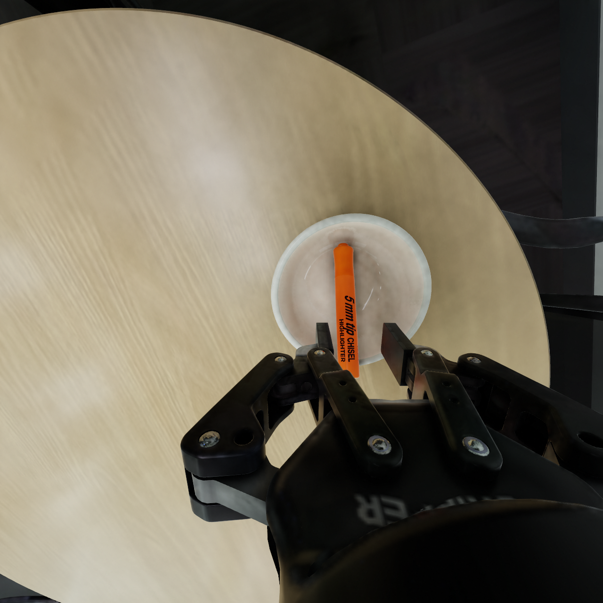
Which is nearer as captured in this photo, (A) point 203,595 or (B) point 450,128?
(A) point 203,595

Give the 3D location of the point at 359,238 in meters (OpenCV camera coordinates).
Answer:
(0.053, -0.058, 0.239)

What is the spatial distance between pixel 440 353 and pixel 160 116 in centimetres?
36.7

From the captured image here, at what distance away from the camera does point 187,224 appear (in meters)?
0.26

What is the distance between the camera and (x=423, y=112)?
0.84 meters

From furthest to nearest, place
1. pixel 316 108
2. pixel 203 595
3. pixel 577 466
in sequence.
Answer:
pixel 203 595 → pixel 316 108 → pixel 577 466

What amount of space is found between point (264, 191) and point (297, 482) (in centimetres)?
23.8

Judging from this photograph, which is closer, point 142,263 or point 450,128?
point 142,263

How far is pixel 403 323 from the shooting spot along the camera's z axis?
0.23 m

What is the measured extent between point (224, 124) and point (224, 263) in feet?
0.41

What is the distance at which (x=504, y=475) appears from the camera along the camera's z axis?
6.7cm

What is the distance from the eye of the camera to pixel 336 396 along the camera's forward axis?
3.43 inches

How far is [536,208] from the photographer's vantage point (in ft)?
3.04

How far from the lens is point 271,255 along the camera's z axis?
26.6 centimetres

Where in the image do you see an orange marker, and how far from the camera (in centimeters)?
[343, 287], 22.9 centimeters

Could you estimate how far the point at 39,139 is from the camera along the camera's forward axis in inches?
9.30

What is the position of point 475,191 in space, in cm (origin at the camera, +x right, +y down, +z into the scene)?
(16.3, -10.4, 24.4)

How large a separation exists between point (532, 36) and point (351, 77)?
3.425 ft
